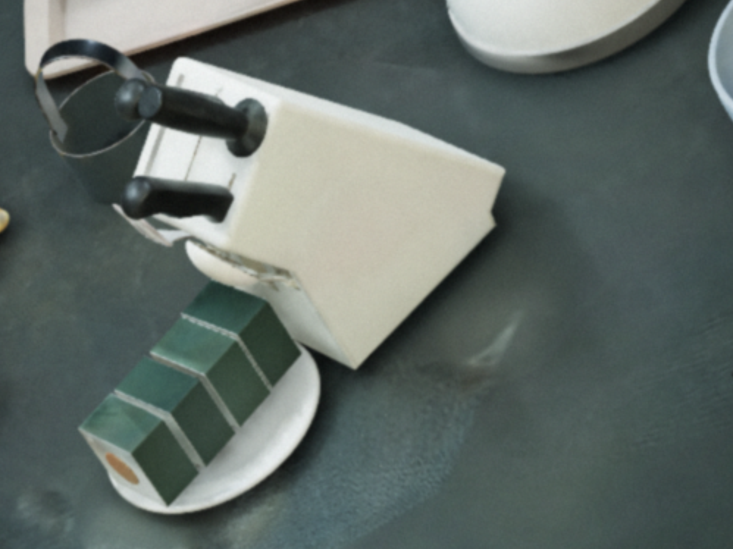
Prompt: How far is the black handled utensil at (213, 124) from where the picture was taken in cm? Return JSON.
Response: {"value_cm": 152}

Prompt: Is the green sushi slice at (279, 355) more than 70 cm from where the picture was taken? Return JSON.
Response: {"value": true}

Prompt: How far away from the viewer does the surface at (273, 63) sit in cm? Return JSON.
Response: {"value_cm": 178}

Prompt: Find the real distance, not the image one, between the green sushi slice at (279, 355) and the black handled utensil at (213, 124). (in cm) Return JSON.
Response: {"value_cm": 13}

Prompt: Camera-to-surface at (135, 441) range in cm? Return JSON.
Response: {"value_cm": 156}

